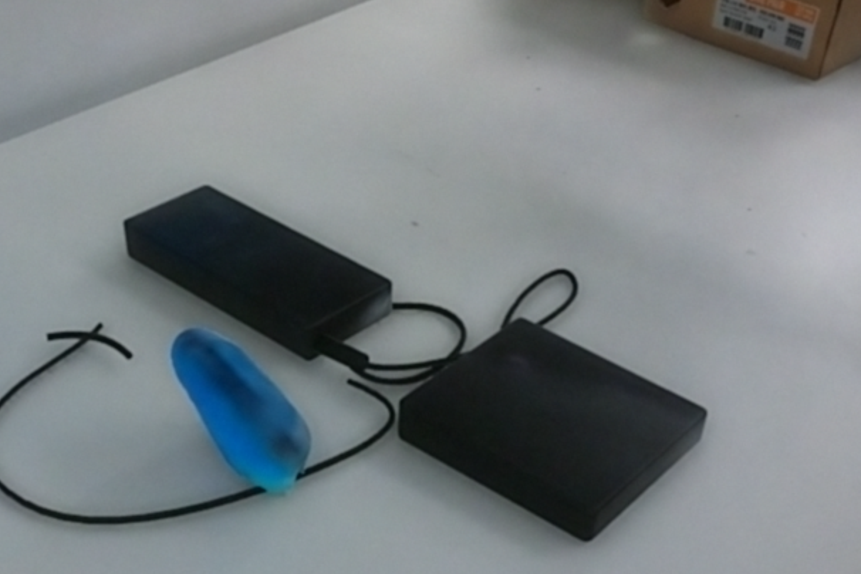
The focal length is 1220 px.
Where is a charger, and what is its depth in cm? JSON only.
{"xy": [573, 466], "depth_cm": 72.0}
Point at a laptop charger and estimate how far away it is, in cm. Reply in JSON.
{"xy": [201, 246], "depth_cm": 90.0}
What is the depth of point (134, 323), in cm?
88.3
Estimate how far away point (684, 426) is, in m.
0.749
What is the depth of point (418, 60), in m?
1.213
